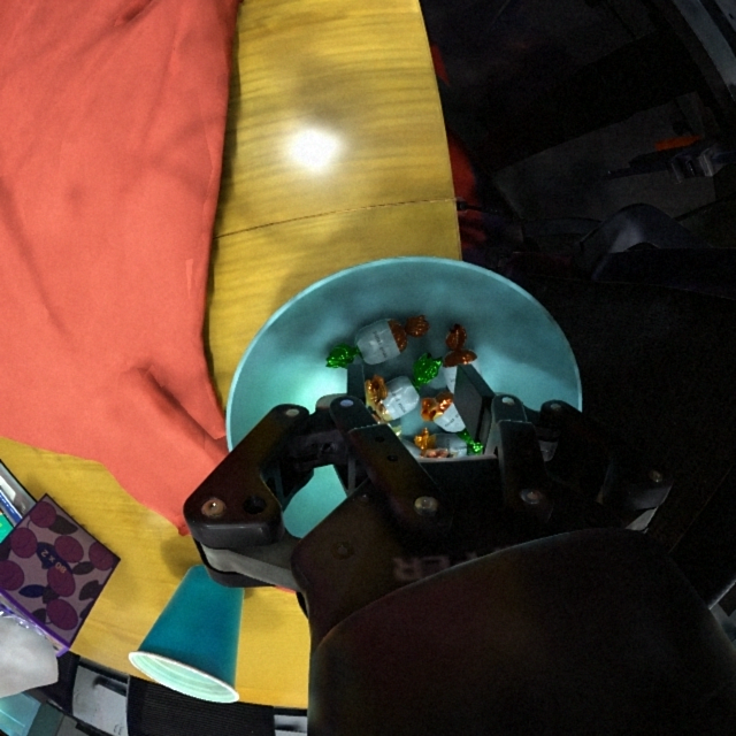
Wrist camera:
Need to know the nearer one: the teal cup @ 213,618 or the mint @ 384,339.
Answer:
the mint
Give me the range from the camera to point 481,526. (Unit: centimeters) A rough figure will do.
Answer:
7 cm
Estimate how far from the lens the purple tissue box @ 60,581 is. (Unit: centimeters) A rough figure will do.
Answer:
21 cm
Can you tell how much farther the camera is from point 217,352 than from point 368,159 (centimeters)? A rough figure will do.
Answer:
4 cm
